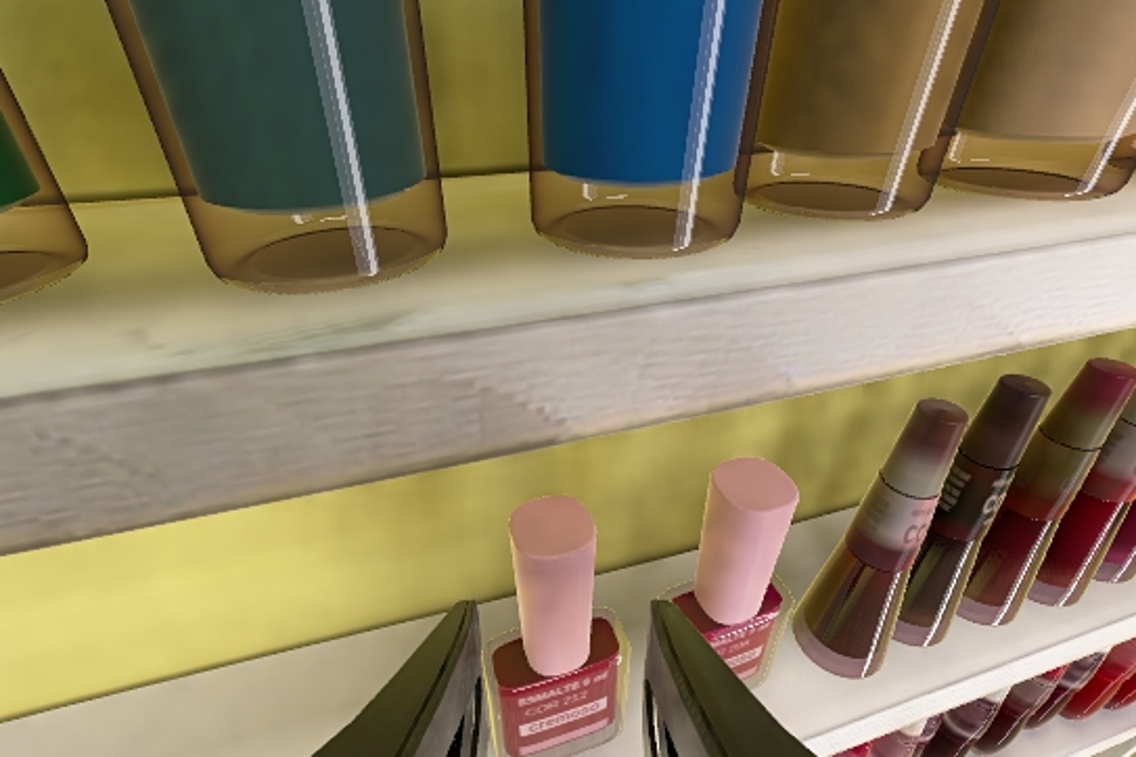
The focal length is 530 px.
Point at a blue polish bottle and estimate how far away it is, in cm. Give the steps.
Location: (641, 113)
Endpoints: (525, 36), (773, 36)
Size in the image = 773 - 525 = 248 px
Actual size ≈ 2.6 cm
Depth = focal length × actual size / size in the image = 530 × 2.6 / 248 = 5.6 cm
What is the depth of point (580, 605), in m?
0.11
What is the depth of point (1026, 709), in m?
0.24
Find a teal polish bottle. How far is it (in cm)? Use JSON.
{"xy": [304, 126], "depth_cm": 4.8}
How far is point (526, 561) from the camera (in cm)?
10.3
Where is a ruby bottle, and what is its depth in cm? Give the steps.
Location: (578, 703)
Endpoints: (487, 641), (619, 622)
Size in the image = √((619 - 487)² + (641 - 622)²) = 133 px
Actual size ≈ 3.4 cm
Depth = focal length × actual size / size in the image = 530 × 3.4 / 133 = 13.5 cm
